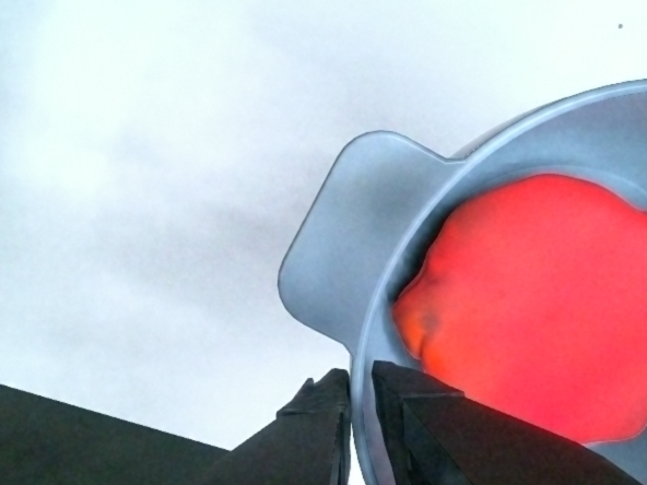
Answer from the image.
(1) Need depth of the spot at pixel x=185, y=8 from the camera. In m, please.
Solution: 0.234 m.
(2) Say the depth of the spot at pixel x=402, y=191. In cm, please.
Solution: 11.2 cm.
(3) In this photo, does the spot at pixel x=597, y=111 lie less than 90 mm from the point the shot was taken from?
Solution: No.
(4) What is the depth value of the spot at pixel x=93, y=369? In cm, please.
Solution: 27.2 cm.
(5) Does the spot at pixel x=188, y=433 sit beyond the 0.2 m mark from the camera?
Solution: Yes.
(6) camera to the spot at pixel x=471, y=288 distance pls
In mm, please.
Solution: 152 mm.
